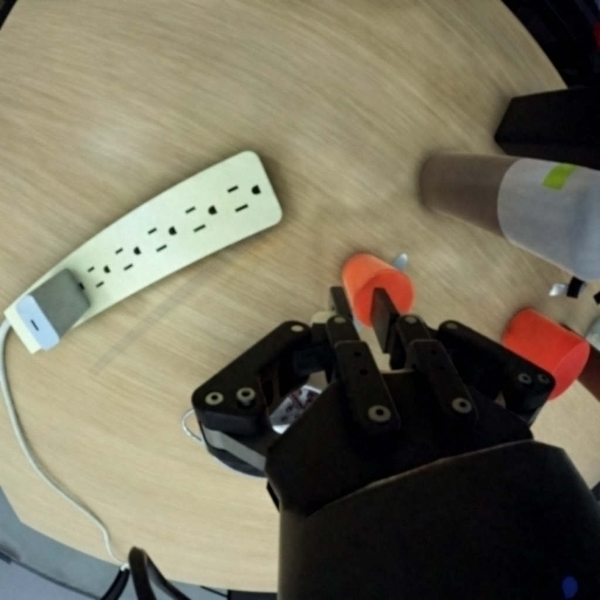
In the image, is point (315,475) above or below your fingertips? below
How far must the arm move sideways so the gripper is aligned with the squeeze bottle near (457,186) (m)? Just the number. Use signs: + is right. 0.059
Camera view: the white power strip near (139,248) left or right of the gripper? left
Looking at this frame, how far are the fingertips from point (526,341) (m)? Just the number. 0.212
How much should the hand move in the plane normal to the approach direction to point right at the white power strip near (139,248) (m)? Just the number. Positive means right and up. -0.138, 0.030
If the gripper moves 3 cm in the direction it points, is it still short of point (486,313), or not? yes
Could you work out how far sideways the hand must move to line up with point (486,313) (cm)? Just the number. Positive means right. 15.6
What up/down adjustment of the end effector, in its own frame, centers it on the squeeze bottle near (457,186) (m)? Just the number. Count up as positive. 0.071
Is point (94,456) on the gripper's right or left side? left
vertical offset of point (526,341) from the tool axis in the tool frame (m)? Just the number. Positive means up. -0.066
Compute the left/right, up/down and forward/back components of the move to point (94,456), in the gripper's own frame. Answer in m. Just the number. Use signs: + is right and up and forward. -0.313, -0.246, 0.022
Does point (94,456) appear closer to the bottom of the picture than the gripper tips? yes
